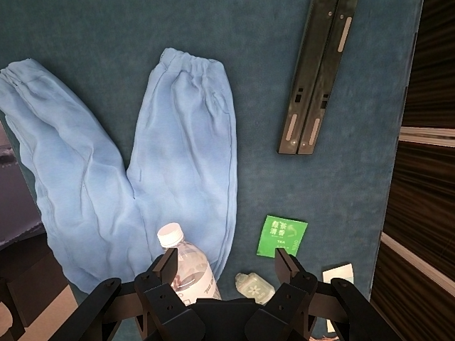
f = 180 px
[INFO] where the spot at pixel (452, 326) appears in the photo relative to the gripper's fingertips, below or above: below
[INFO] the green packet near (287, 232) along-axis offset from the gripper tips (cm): 20.3
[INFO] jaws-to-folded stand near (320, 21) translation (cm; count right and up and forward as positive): (13.6, 29.0, 10.8)
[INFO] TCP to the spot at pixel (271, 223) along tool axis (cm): 19.9
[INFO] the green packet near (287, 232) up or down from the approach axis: down
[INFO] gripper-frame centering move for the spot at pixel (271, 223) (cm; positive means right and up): (9.1, -3.6)
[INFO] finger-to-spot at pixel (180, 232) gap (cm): 9.2
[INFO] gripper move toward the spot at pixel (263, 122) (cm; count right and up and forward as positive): (6.4, 15.6, 15.7)
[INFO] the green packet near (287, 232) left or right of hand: right
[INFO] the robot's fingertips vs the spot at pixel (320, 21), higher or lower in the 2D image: lower
